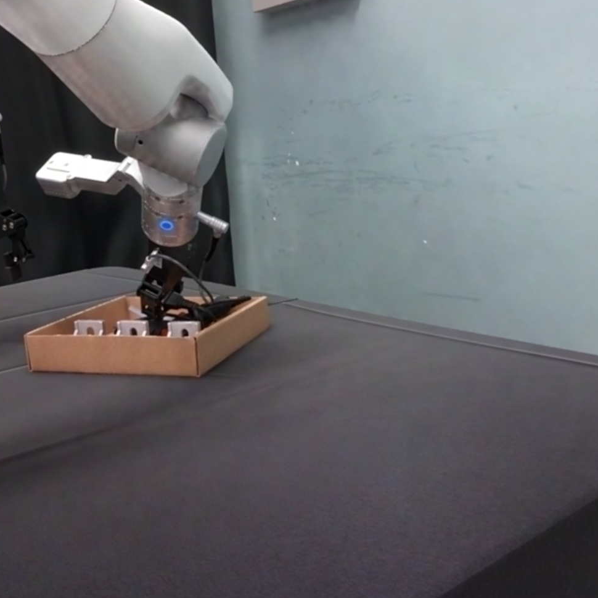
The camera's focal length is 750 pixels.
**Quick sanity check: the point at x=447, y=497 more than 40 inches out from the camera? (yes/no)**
no

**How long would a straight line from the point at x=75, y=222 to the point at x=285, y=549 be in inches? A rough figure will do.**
54

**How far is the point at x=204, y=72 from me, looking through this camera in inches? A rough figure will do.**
24

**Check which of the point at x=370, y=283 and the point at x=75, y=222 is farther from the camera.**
point at x=75, y=222

